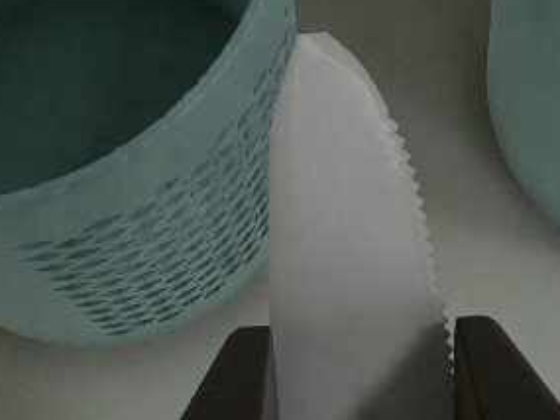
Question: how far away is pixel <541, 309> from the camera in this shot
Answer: 277mm.

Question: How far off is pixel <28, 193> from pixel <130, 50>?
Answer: 124mm.

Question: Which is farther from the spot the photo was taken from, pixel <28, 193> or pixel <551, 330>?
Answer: Pixel <551, 330>.

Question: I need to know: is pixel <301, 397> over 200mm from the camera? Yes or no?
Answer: No.

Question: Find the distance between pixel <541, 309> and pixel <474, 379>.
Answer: 183mm.

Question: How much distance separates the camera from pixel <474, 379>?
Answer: 98mm.

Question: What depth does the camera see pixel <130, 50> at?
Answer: 298mm.

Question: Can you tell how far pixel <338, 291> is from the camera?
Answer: 114mm.

